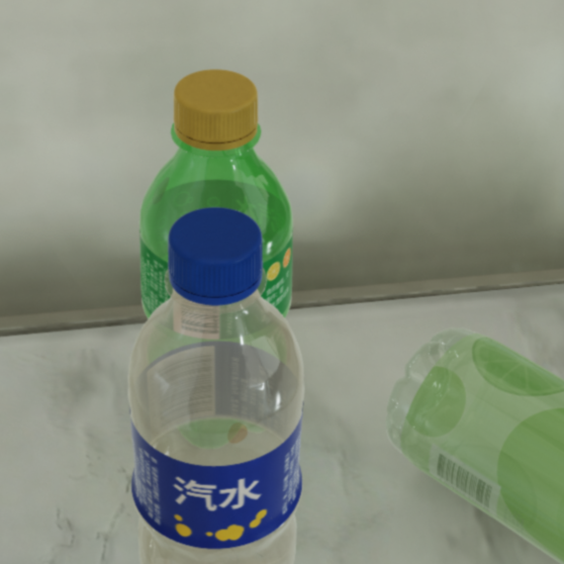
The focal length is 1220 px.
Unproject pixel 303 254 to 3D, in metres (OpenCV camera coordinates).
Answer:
(0.011, -0.015, 0.647)

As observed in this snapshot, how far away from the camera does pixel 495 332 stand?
573mm

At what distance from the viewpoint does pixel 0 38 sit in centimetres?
53.8

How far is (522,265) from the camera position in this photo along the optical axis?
67.9cm

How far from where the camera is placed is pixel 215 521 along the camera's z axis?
397 millimetres

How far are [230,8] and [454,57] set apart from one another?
0.374 feet

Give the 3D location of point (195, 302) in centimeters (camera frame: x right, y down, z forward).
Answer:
(-2.5, 0.6, 35.7)

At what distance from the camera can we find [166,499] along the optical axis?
0.397 meters

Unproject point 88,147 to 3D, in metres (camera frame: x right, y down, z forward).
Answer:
(-0.093, -0.064, 0.583)

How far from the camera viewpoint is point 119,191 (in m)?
0.602

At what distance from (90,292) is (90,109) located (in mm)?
112

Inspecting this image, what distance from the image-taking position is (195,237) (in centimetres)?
35.4

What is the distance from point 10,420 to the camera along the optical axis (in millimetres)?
523

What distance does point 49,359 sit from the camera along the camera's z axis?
1.809 ft
